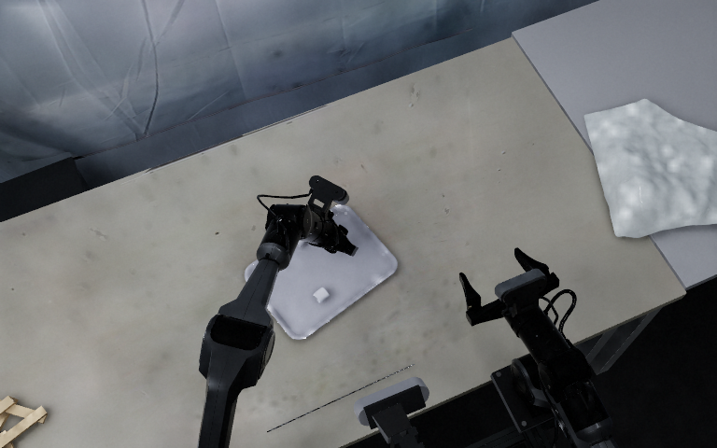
Estimate depth: the white bag at (663, 152). Report lengths in m. Just the number.

1.6

What's the range from the camera to pixel (461, 228) (m)? Just the number.

1.6

Depth reading at pixel (583, 17) (m)? Just the number.

1.8

Depth to pixel (378, 34), please. Report lengths in m. Just the number.

1.8

Under 3.2 m from the camera, pixel (419, 16)?

yes

Who's closer to the camera, pixel (695, 49) or pixel (24, 17)?

pixel (24, 17)

I want to know how far pixel (577, 287) is from the camera. Report lengths in m. Just the number.

1.5

how far is the white bag at (663, 152) from pixel (419, 16) in real life
Report lengths in m. Just the number.

0.6

